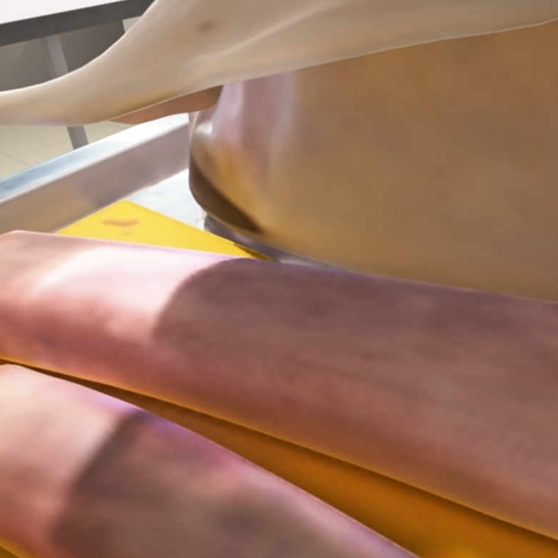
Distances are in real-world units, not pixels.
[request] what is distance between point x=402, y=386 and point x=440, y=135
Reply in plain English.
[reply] Straight line: 8.2 cm.
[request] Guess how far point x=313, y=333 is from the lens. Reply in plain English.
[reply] 12.7 cm from the camera.
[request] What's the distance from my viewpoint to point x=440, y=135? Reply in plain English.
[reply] Close to 15.7 cm.
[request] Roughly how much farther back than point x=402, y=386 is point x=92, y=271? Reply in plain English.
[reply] It's 4.5 cm deeper.
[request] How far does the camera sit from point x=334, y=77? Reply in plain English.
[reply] Looks like 17.2 cm.
